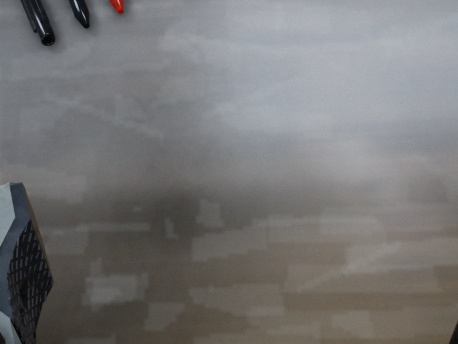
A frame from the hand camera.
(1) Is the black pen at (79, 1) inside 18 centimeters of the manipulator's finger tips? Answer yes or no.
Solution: No
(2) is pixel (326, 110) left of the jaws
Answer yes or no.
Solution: No
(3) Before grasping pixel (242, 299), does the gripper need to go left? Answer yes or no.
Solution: Yes
